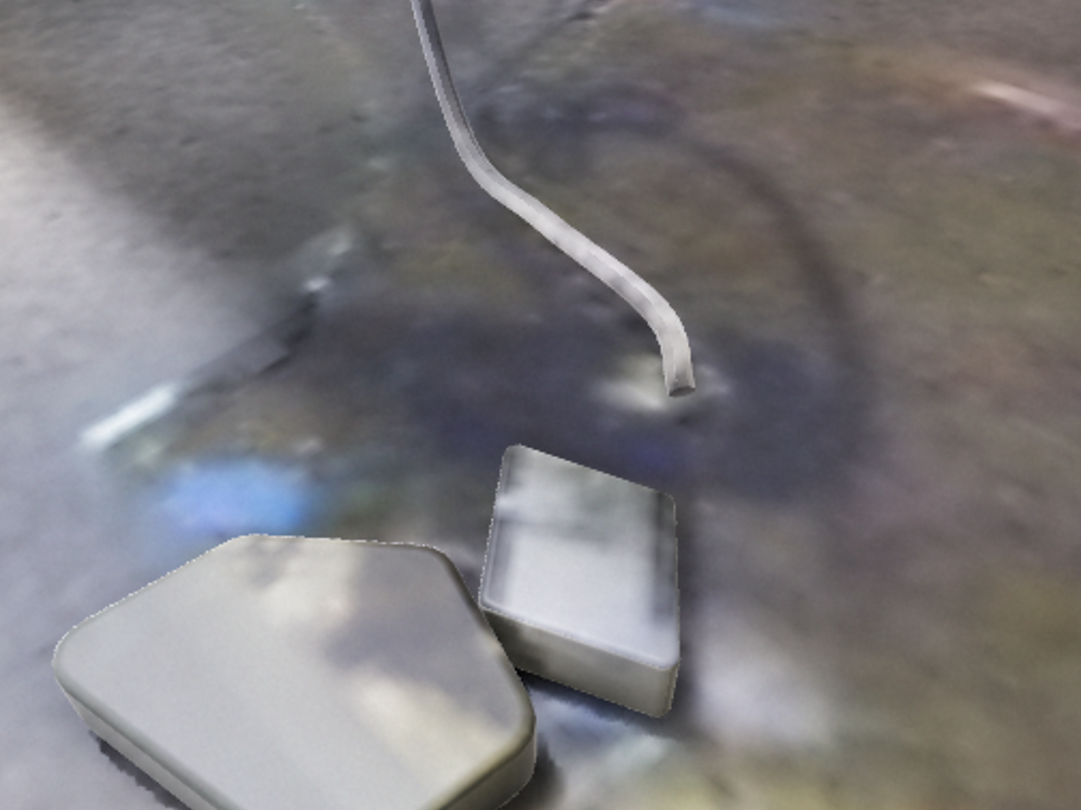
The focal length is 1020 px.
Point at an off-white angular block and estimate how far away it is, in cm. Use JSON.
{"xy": [307, 684], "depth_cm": 24.5}
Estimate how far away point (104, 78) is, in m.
0.527
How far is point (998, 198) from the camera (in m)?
0.401
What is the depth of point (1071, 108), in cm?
44.1
